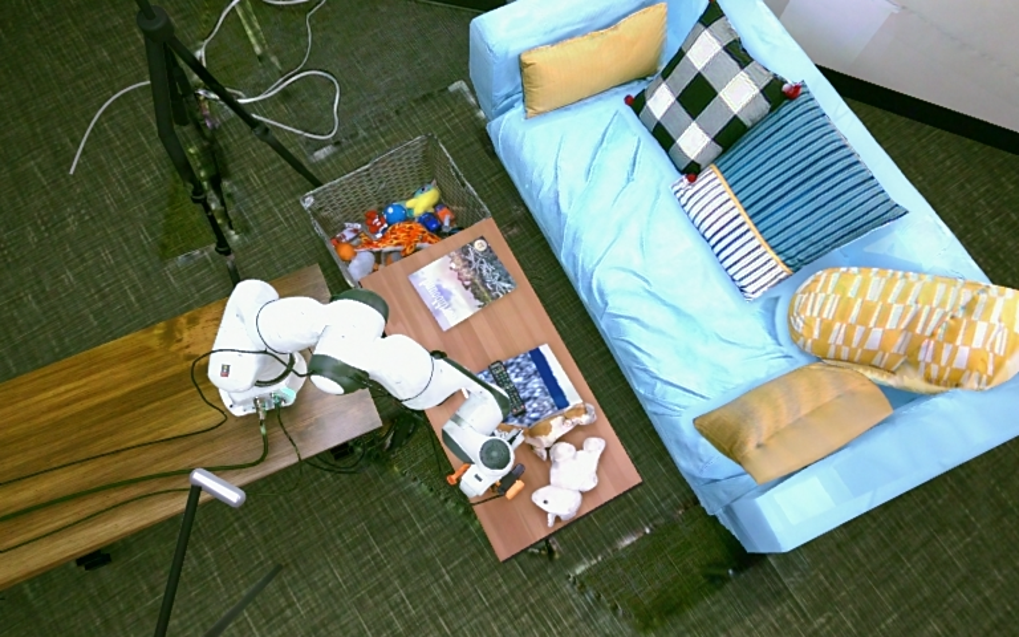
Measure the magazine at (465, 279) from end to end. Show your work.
Actual span ≈ 25.4 cm
Edge pixels: (426, 304), (498, 259)
Span in pixels = sqrt((498 - 426)^2 + (304 - 259)^2) = 85 px
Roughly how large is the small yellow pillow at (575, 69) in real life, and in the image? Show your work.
Actual span ≈ 51.1 cm
Edge pixels: (521, 89), (667, 37)
Span in pixels = sqrt((667 - 521)^2 + (89 - 37)^2) = 155 px
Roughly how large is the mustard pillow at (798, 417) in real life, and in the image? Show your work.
Actual span ≈ 45.2 cm
Edge pixels: (724, 455), (872, 381)
Span in pixels = sqrt((872 - 724)^2 + (455 - 381)^2) = 165 px
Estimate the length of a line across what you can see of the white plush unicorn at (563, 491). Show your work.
Actual span ≈ 21.6 cm
Edge pixels: (549, 526), (580, 450)
Span in pixels = sqrt((580 - 549)^2 + (526 - 450)^2) = 82 px
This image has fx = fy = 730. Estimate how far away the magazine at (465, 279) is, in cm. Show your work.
Distance = focal length * actual span / span in pixels = 730 * 25.4 / 85 = 218.1 cm
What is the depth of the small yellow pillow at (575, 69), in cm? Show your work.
Distance = focal length * actual span / span in pixels = 730 * 51.1 / 155 = 240.7 cm
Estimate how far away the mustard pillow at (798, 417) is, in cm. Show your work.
Distance = focal length * actual span / span in pixels = 730 * 45.2 / 165 = 200.0 cm
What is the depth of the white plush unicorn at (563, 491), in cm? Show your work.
Distance = focal length * actual span / span in pixels = 730 * 21.6 / 82 = 192.3 cm
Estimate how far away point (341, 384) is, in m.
1.372
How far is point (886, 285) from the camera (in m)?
2.056
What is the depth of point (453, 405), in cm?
204.3
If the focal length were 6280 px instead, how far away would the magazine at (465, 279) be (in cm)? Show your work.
Distance = focal length * actual span / span in pixels = 6280 * 25.4 / 85 = 1876.6 cm
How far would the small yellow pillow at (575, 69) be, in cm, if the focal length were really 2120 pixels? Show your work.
Distance = focal length * actual span / span in pixels = 2120 * 51.1 / 155 = 698.9 cm
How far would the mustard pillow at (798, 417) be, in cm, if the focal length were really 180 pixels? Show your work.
Distance = focal length * actual span / span in pixels = 180 * 45.2 / 165 = 49.3 cm
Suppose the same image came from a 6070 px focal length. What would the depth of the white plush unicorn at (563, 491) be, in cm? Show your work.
Distance = focal length * actual span / span in pixels = 6070 * 21.6 / 82 = 1598.9 cm
